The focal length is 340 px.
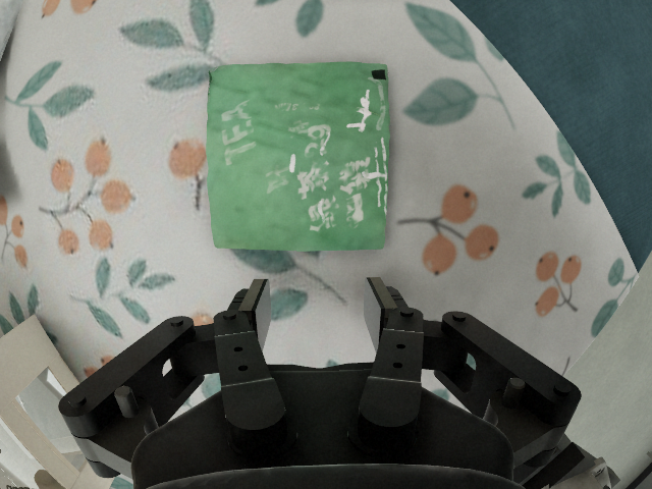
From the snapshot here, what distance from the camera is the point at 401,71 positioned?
0.511ft

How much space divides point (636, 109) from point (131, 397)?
33.0 cm

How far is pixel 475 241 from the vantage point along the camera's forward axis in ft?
0.59

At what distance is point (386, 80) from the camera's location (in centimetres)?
15.3

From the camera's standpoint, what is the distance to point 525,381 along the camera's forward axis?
73mm

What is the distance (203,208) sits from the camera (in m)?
0.17

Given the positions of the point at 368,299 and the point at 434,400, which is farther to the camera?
the point at 368,299

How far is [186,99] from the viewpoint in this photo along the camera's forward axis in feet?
0.51

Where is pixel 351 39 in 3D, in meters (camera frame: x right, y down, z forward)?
(0.013, -0.105, 0.151)

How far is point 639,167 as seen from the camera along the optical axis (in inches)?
6.83

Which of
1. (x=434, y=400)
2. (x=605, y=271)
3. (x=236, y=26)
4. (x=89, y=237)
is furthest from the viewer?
(x=605, y=271)

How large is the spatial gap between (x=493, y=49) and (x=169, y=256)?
21.9cm

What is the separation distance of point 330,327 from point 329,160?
0.09 metres

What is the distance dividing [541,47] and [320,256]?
0.617 feet

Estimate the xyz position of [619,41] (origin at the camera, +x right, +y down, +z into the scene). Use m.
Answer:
(0.218, -0.151, 0.148)

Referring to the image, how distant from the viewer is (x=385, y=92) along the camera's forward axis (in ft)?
0.51

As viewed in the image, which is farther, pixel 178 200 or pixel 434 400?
pixel 178 200

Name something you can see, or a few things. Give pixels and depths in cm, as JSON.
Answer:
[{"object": "green tea bag packet", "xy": [292, 148], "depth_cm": 15.8}]
